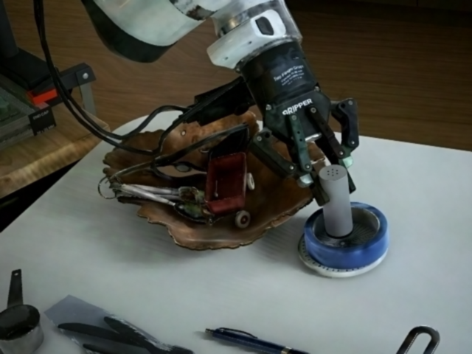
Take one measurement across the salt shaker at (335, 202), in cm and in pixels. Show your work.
True size ≈ 8.5 cm
Edge pixels: (331, 164), (339, 236)
Apparent size = √((339 - 331)² + (236 - 164)²) = 72 px
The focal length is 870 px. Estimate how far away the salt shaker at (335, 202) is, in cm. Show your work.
Distance from the camera = focal length · true size / apparent size = 870 · 8.5 / 72 = 102.7 cm
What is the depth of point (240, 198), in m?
1.034
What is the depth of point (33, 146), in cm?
129.3
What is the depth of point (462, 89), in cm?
270.0
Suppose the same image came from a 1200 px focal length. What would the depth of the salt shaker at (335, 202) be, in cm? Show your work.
Distance from the camera = focal length · true size / apparent size = 1200 · 8.5 / 72 = 141.7 cm
